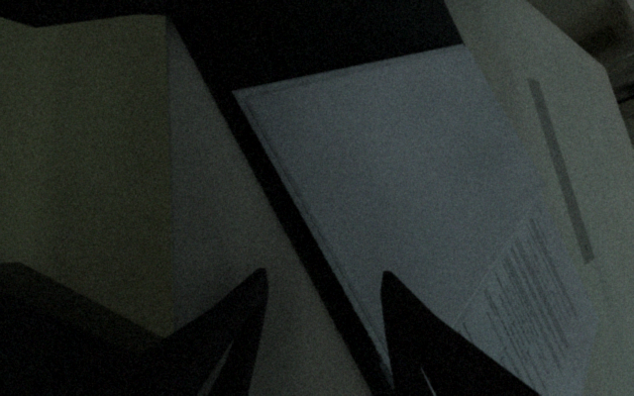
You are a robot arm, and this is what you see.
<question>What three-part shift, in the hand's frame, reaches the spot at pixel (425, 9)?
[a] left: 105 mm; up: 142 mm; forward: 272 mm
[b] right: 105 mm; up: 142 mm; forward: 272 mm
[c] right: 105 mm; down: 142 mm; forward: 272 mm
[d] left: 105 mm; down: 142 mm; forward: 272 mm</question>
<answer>b</answer>
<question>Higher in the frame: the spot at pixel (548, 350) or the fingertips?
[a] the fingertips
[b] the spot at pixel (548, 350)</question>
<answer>a</answer>
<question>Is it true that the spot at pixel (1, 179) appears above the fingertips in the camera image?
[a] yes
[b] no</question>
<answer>a</answer>
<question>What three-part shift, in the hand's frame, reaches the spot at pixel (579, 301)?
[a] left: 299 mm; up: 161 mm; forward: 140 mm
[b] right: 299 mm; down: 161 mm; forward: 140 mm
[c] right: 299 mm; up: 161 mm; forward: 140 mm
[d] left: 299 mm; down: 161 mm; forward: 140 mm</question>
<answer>b</answer>
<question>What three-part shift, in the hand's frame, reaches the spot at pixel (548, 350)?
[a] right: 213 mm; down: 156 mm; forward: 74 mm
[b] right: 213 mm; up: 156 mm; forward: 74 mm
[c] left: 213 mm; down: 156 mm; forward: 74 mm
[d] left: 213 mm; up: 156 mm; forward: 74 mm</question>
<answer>a</answer>
